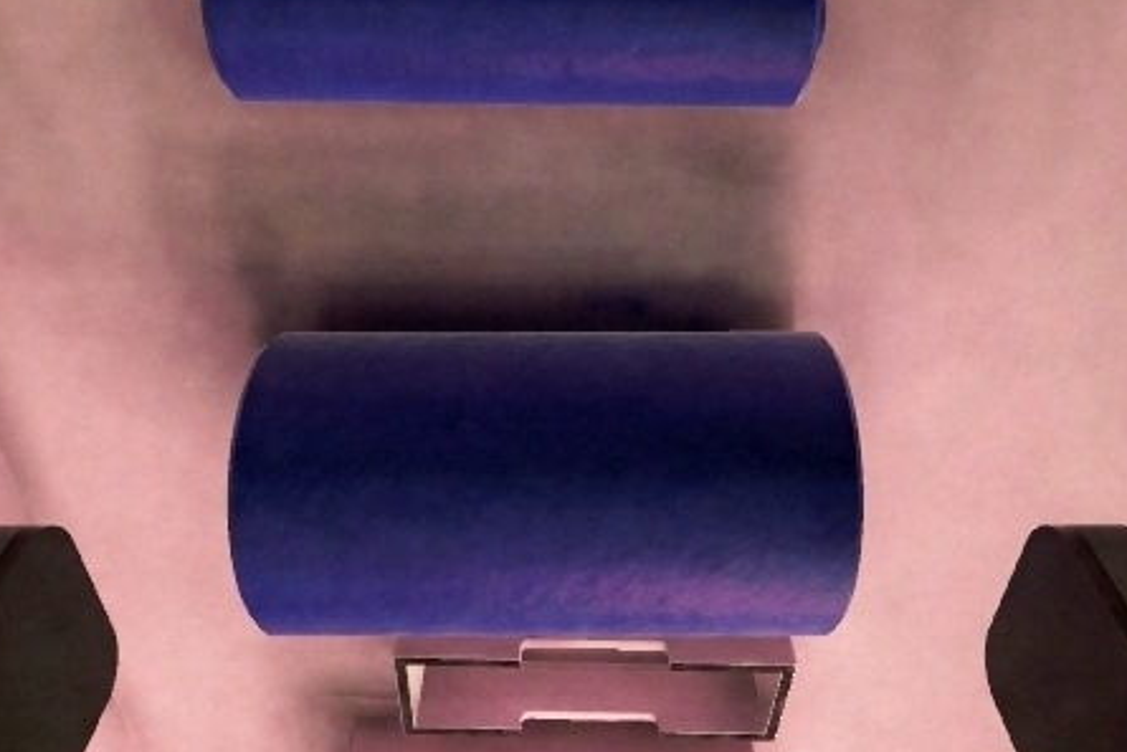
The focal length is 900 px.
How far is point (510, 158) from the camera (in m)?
0.092
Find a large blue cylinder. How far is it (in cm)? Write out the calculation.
Position in the image: (403, 505)
Endpoints: (227, 483), (863, 483)
Size in pixels = 863 - 227 = 636 px
Real size ≈ 5.7 cm
Depth = focal length × real size / size in pixels = 900 × 5.7 / 636 = 8.1 cm
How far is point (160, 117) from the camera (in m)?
0.090
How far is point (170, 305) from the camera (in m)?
0.103
